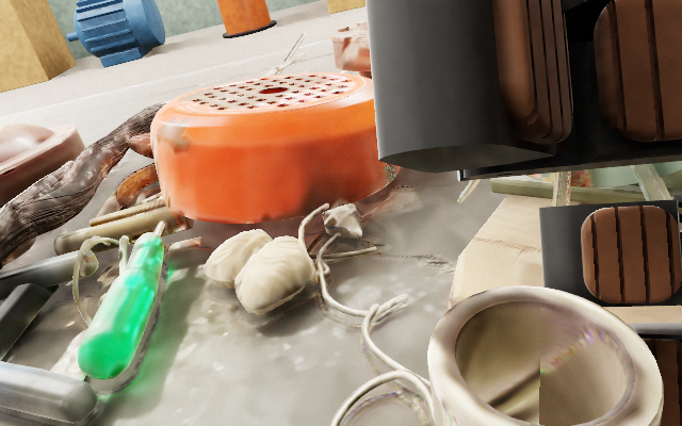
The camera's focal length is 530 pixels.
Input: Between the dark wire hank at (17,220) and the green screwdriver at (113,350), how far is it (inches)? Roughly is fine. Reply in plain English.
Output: The direct distance between the green screwdriver at (113,350) and the dark wire hank at (17,220) works out to 5 inches.
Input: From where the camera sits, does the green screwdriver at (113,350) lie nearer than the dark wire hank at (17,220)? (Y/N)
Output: Y
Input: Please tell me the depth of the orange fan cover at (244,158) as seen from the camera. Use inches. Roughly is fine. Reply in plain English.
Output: From the lens, the orange fan cover at (244,158) is about 10 inches away.
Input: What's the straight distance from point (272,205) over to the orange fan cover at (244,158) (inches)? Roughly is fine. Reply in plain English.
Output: Taking depth into account, point (272,205) and the orange fan cover at (244,158) are 1 inch apart.
